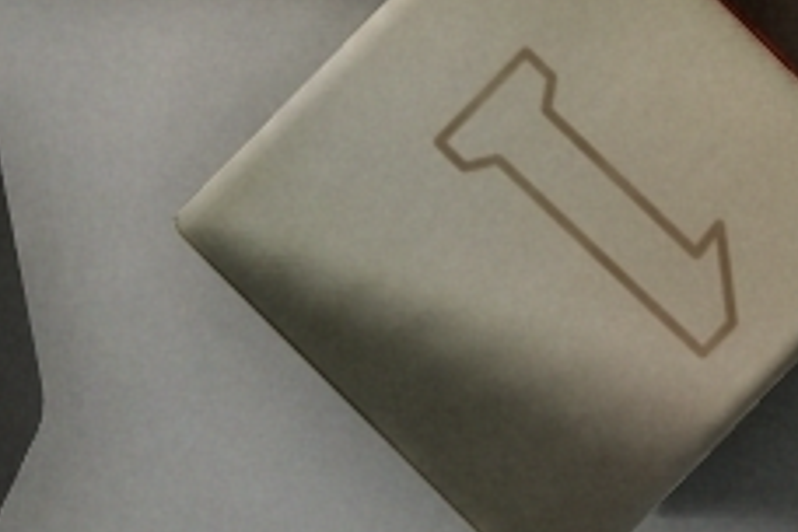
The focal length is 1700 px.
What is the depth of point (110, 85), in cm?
12.3
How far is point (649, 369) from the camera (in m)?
0.091
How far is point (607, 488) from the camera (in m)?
0.091
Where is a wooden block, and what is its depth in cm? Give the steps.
Location: (544, 365)
Endpoints: (362, 416), (748, 24)
Span in pixels = √((748 − 362)² + (416 − 24)²) = 550 px
Actual span ≈ 3.0 cm
Distance = focal length × actual span ÷ span in pixels = 1700 × 3.0 ÷ 550 = 9.3 cm
